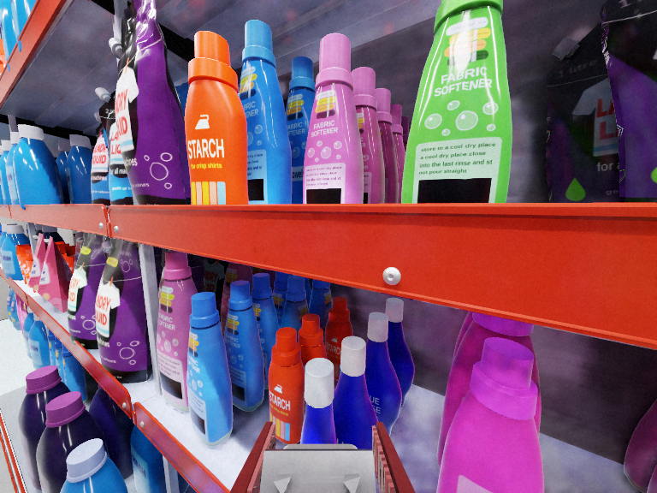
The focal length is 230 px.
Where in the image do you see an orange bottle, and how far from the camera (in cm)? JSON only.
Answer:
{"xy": [213, 181], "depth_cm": 21.4}

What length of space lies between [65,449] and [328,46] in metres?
0.810

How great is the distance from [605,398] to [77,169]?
131.6 cm

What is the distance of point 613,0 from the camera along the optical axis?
0.201 metres

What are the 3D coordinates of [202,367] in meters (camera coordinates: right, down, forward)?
(-0.171, 0.164, 0.315)

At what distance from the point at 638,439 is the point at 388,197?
0.437 m

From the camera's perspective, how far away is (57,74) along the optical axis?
54.2 centimetres

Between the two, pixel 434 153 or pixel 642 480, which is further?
pixel 642 480

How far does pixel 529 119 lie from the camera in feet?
1.078

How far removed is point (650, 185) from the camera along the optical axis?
0.194m

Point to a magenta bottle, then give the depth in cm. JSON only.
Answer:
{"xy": [484, 432], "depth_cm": 19.6}

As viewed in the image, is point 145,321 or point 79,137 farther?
point 79,137

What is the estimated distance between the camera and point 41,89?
609mm

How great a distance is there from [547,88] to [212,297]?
0.513 m

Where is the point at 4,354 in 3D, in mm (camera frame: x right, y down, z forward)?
(-1431, 478, 1028)

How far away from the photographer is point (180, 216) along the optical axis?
0.236 meters

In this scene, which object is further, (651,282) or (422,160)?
(422,160)

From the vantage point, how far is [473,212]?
10.1cm

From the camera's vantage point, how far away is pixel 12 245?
1.003m
